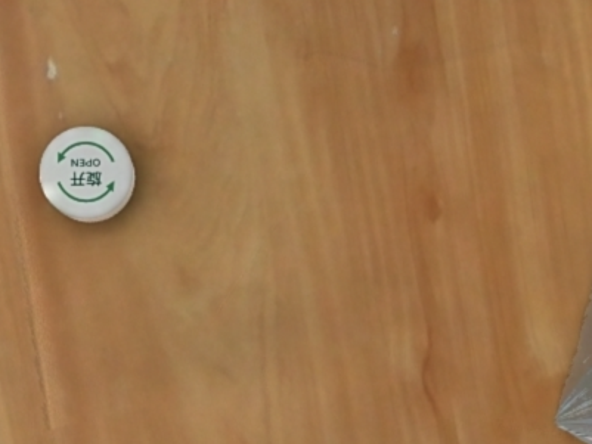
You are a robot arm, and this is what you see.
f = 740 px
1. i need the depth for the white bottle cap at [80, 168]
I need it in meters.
Around 0.231m.
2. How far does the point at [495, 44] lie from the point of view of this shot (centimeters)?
It's 27.8cm away.
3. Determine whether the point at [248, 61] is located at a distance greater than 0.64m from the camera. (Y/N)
N
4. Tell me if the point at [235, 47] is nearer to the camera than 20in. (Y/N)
Y
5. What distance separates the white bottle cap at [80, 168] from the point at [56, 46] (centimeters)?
Around 4.7cm.
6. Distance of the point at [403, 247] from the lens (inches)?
About 10.5in.
